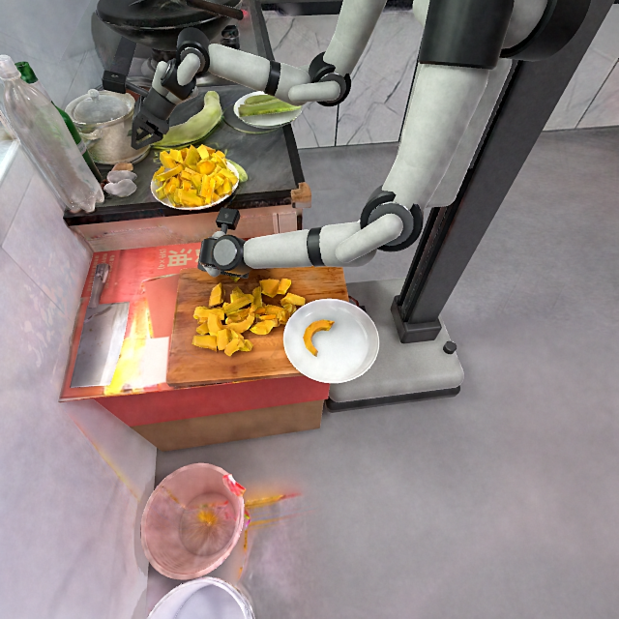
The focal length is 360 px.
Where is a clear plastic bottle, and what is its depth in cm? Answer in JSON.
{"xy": [70, 180], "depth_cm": 76.0}
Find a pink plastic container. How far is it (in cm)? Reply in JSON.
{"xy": [189, 529], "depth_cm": 111.4}
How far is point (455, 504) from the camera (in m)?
1.168
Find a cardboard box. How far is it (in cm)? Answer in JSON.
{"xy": [224, 429], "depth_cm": 115.2}
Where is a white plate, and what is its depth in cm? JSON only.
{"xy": [338, 352], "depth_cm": 76.9}
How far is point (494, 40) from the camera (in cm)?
38.1
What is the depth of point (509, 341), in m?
1.512
